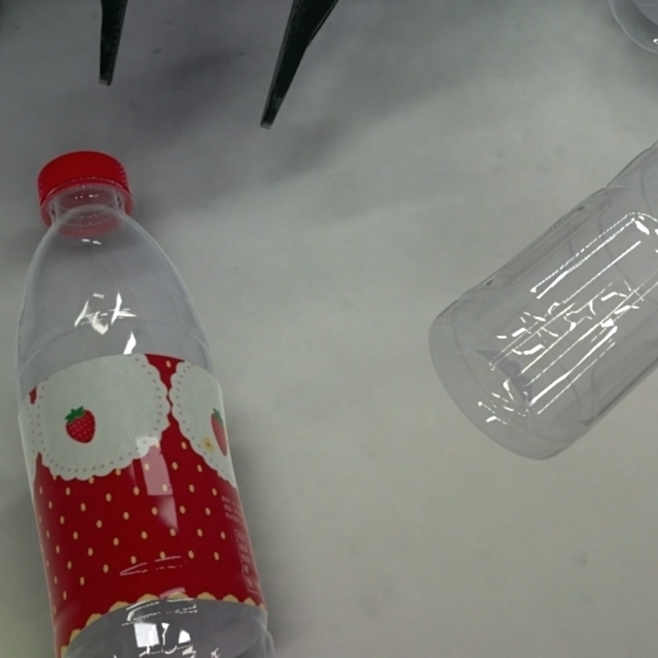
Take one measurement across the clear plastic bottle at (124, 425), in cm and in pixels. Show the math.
Actual span ≈ 6.4 cm
Edge pixels: (21, 442), (223, 410)
Span in pixels = √((223 - 21)² + (442 - 410)²) = 205 px
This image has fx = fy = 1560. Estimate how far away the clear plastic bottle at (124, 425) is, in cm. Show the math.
Distance from the camera = focal length × actual span / span in pixels = 1560 × 6.4 / 205 = 48.7 cm
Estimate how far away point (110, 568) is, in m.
0.456
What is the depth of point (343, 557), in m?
0.539
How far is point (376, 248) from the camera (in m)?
0.608
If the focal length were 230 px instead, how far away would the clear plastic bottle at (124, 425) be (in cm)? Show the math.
Distance from the camera = focal length × actual span / span in pixels = 230 × 6.4 / 205 = 7.2 cm
